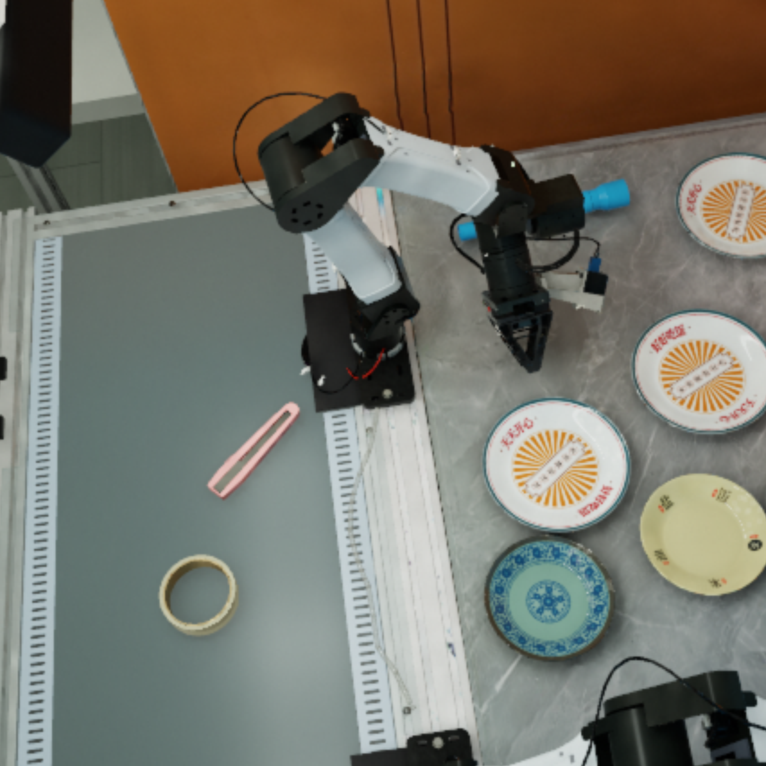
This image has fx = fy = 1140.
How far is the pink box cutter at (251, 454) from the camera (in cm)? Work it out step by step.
True size ≈ 15.3 cm
Edge pixels: (213, 493), (299, 407)
Size in the image = sqrt((299 - 213)^2 + (493 - 407)^2) = 122 px
Distance = focal length * true size / size in the image = 1140 * 15.3 / 122 = 143.0 cm
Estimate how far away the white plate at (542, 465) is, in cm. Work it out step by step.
True size ≈ 17.8 cm
Edge pixels: (482, 464), (631, 464)
Size in the image = 631 - 482 = 149 px
Distance = focal length * true size / size in the image = 1140 * 17.8 / 149 = 136.2 cm
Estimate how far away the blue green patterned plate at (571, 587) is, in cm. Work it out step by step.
True size ≈ 14.6 cm
Edge pixels: (484, 598), (614, 598)
Size in the image = 614 - 484 = 130 px
Distance = focal length * true size / size in the image = 1140 * 14.6 / 130 = 128.0 cm
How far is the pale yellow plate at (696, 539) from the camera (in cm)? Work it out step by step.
True size ≈ 14.6 cm
Edge pixels: (659, 488), (752, 580)
Size in the image = sqrt((752 - 659)^2 + (580 - 488)^2) = 131 px
Distance = focal length * true size / size in the image = 1140 * 14.6 / 131 = 127.1 cm
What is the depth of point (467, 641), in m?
1.299
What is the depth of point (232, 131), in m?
1.592
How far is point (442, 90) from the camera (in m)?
1.567
